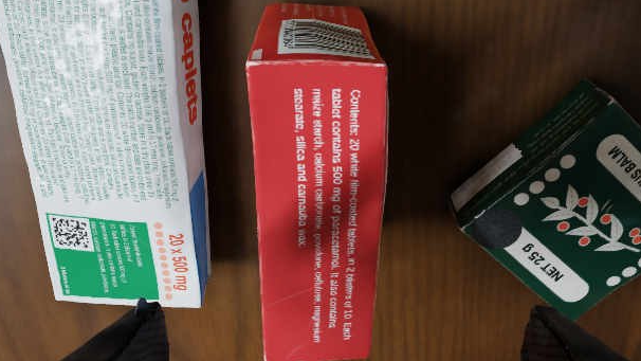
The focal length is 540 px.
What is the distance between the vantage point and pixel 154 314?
0.09 m

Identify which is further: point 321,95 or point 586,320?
point 586,320

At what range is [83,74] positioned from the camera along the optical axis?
0.15m

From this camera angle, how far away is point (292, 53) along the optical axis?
112mm

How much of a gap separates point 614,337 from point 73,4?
9.58 inches

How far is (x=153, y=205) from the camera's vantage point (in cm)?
17.0

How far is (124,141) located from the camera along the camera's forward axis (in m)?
0.16

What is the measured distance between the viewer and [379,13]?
0.17 m

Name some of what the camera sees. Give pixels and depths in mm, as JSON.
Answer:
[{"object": "dark green small box", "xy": [554, 183], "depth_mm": 169}]

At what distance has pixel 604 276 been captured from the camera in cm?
18.7

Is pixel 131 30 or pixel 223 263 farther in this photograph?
pixel 223 263

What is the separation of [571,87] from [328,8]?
89mm

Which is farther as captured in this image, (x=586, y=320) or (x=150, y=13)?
(x=586, y=320)

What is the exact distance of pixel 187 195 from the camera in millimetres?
173

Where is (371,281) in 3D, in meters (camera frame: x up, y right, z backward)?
(-0.026, 0.013, -0.136)

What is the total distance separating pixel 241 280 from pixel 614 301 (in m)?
0.16

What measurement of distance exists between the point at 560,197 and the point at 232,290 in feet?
0.43

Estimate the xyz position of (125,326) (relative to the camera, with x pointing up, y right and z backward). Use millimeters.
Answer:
(-23, -31, -86)
